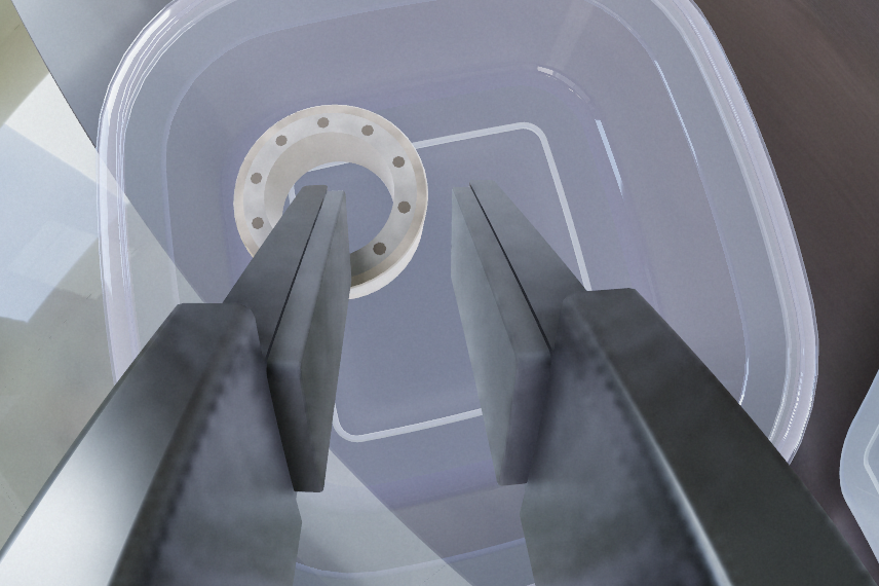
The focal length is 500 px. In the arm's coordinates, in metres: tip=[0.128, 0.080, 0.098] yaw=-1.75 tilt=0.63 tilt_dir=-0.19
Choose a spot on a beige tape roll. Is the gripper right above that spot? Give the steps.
Beige tape roll: pixel (355, 126)
Going straight down, the gripper lands at: (399, 247)
Error right in the image ≈ -0.008 m
Error up in the image ≈ 0.027 m
Image right, in the arm's axes = (cos(yaw), sin(yaw)) = (cos(-1.75), sin(-1.75)) = (-0.178, -0.984)
Image up, in the arm's axes = (-sin(yaw), cos(yaw)) = (0.984, -0.178)
Move = error right × image right + error up × image up = -0.008 × (-0.178, -0.984) + 0.027 × (0.984, -0.178) = (0.028, 0.003) m
Goal = tip + move = (0.128, 0.080) + (0.028, 0.003) = (0.156, 0.083) m
Distance to move = √(0.028² + 0.003²) = 0.028 m
Lined up (within 0.02 m)? 0.028 ≥ 0.02, so no
